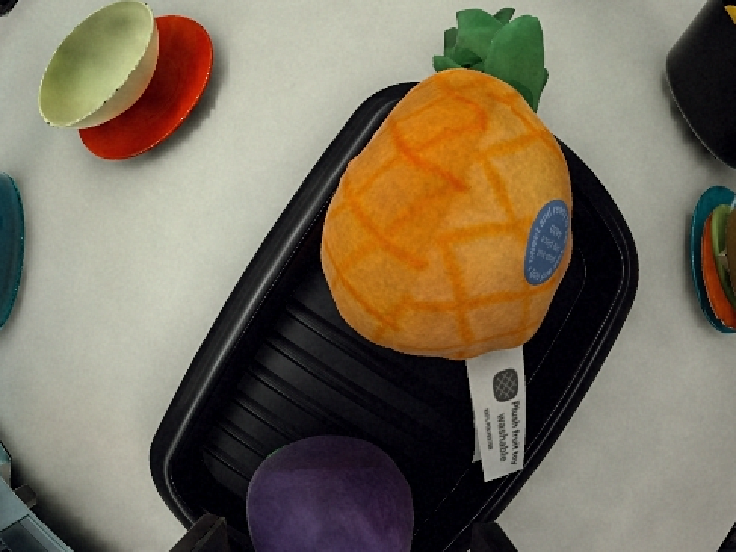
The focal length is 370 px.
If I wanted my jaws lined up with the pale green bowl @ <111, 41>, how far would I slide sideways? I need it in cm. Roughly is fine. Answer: left by 15
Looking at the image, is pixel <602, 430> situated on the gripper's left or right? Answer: right
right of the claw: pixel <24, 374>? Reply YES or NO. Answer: NO
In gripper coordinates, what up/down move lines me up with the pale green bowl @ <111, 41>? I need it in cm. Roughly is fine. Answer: up by 24
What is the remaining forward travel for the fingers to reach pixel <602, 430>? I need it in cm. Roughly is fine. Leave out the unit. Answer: 6
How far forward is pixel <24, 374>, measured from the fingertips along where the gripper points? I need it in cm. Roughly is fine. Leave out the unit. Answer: 6
